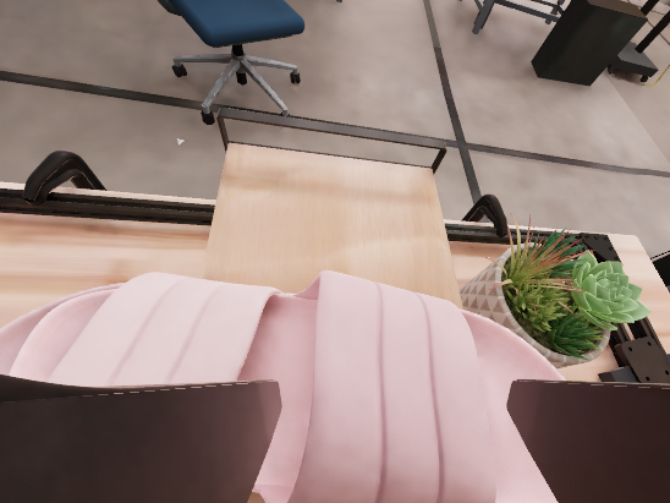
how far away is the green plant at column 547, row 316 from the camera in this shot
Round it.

24cm.

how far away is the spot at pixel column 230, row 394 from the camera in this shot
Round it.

7cm.

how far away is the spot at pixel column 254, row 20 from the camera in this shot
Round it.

138cm.

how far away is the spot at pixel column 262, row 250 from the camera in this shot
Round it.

23cm.

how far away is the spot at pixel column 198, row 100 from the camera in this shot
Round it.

175cm.

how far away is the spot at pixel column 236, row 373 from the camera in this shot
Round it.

13cm.

